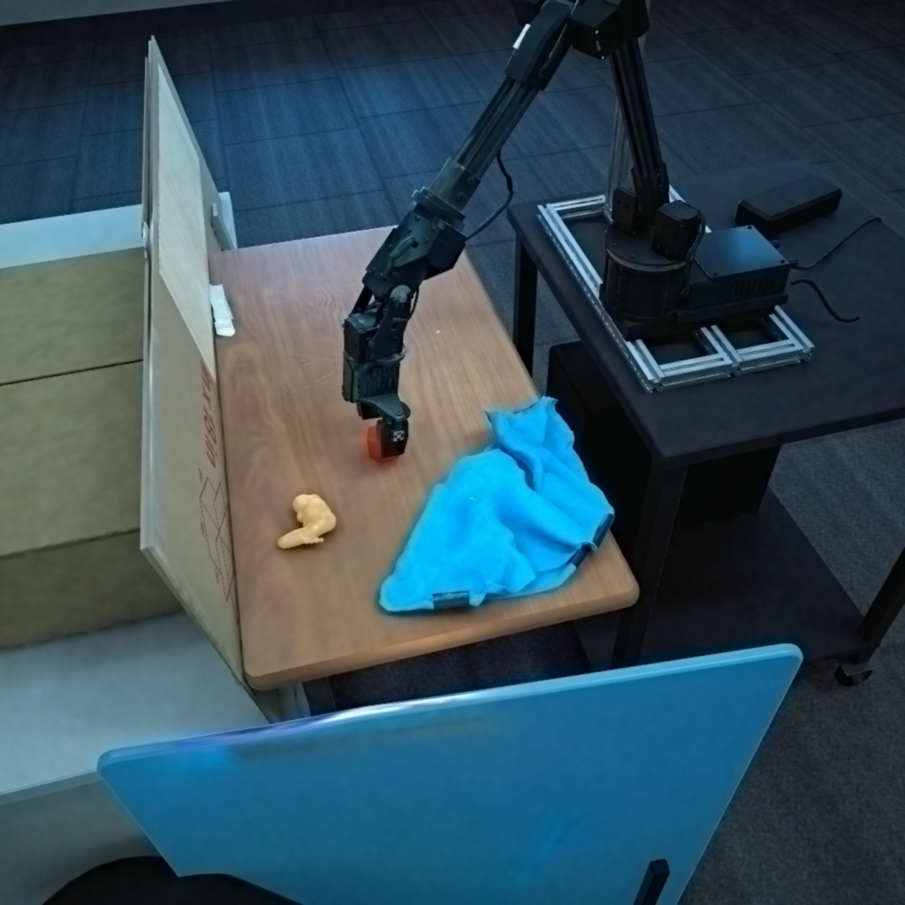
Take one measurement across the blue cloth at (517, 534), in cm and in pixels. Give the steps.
Real size ≈ 14.5 cm
Opposite edges: (439, 483), (574, 571)
Size in pixels = sqrt((574 - 439)^2 + (571 - 483)^2) = 161 px
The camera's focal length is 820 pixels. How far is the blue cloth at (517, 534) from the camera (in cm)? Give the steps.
Depth = focal length * real size / size in pixels = 820 * 14.5 / 161 = 73.9 cm
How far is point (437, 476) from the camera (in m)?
0.809
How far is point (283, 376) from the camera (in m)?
0.925
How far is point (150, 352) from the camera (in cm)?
69.1
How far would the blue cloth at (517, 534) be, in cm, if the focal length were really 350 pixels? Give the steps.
Depth = focal length * real size / size in pixels = 350 * 14.5 / 161 = 31.5 cm
